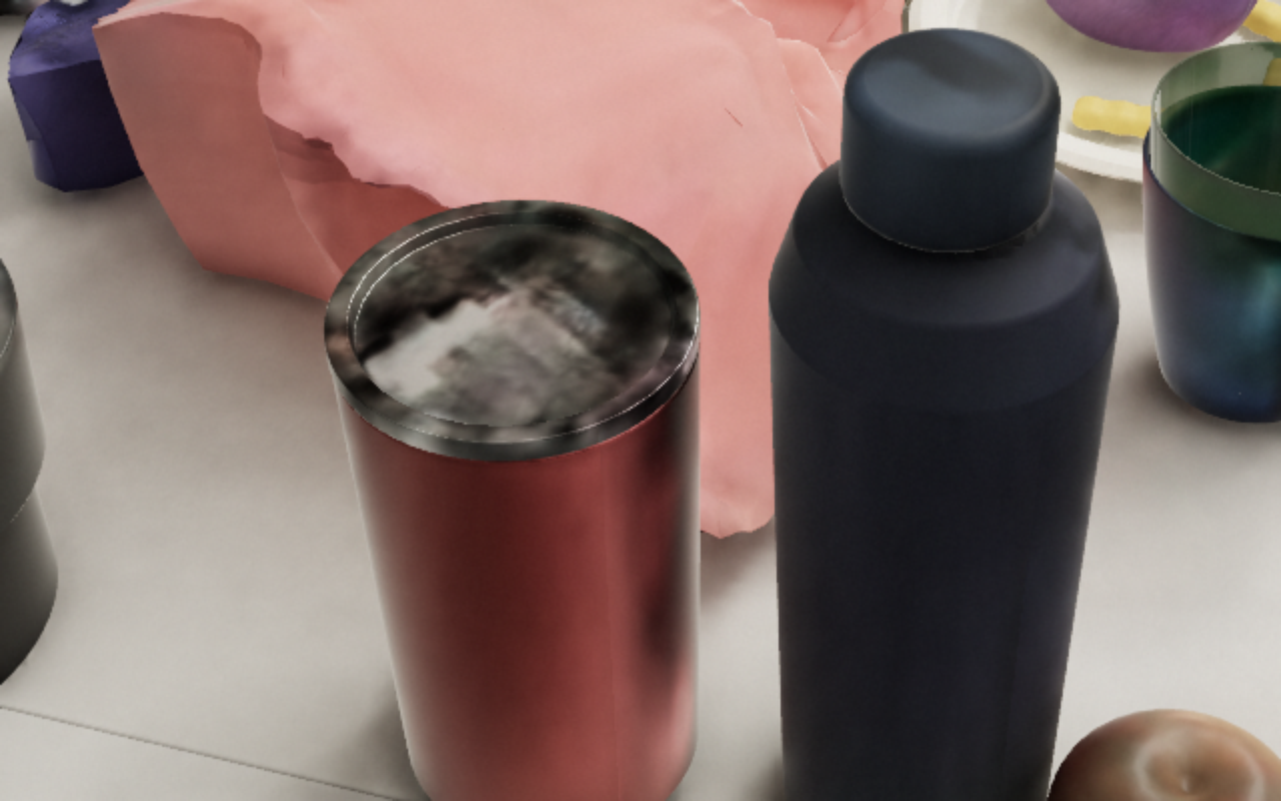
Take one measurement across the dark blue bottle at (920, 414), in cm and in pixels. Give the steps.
True size ≈ 7.0 cm
Endpoints: (772, 414), (1104, 414)
Size in pixels = 1104 - 772 = 332 px
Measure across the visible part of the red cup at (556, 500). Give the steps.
True size ≈ 7.9 cm
Endpoints: (358, 500), (700, 500)
Size in pixels = 700 - 358 = 342 px
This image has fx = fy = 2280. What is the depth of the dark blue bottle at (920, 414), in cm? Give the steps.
Depth = focal length · true size / size in pixels = 2280 · 7.0 / 332 = 48.1 cm
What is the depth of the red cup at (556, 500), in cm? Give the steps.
Depth = focal length · true size / size in pixels = 2280 · 7.9 / 342 = 52.7 cm
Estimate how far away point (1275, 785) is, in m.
0.520
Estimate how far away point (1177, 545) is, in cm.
65.0
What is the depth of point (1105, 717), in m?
0.605
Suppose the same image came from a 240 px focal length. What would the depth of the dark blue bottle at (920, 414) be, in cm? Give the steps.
Depth = focal length · true size / size in pixels = 240 · 7.0 / 332 = 5.1 cm
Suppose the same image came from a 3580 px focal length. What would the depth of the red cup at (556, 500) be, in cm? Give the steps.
Depth = focal length · true size / size in pixels = 3580 · 7.9 / 342 = 82.7 cm
